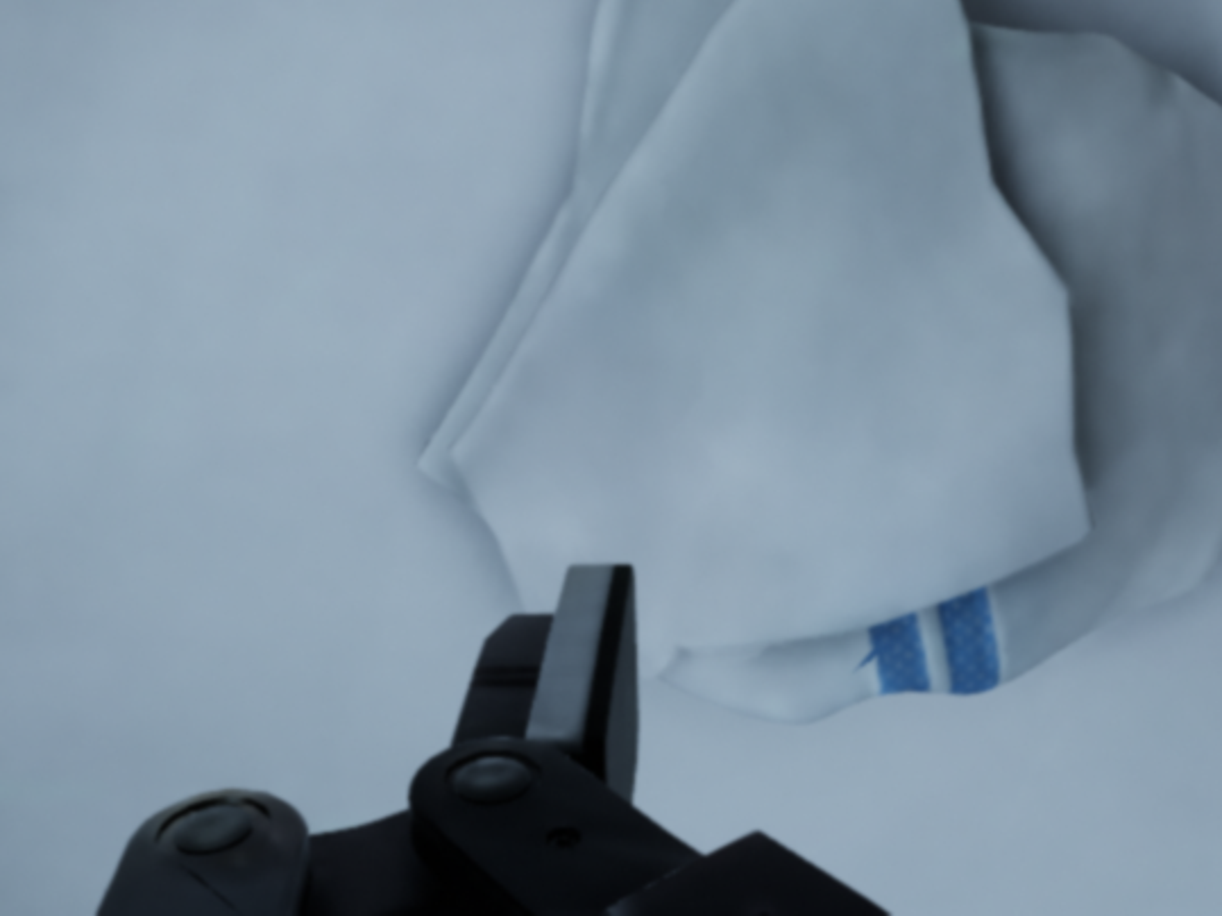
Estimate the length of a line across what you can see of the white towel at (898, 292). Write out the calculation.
Actual span ≈ 13.4 cm
Opposite edges: (743, 715), (996, 27)
Span in the image = √((996 - 743)² + (715 - 27)²) = 733 px
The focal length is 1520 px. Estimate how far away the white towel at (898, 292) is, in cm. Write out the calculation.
Depth = focal length · actual span / span in the image = 1520 · 13.4 / 733 = 27.8 cm
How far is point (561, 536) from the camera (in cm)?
30.7
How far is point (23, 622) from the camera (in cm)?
34.4
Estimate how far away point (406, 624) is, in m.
0.346
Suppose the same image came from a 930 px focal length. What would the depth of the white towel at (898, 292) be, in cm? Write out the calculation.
Depth = focal length · actual span / span in the image = 930 · 13.4 / 733 = 17.0 cm
